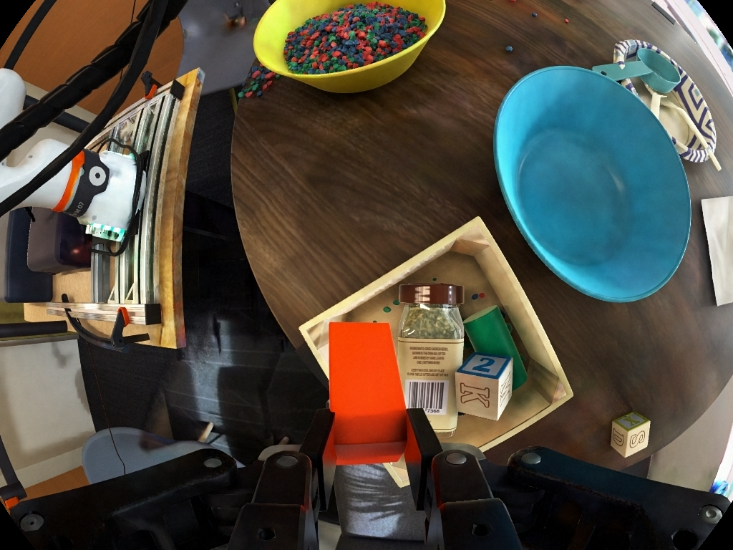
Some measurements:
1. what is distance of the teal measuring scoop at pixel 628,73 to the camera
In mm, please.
155 mm
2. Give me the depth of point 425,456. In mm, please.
69 mm
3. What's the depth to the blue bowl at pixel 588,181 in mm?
202 mm
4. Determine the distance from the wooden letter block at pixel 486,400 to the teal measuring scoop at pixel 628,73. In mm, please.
322 mm
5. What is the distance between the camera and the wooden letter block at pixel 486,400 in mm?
158 mm
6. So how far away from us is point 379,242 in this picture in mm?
240 mm
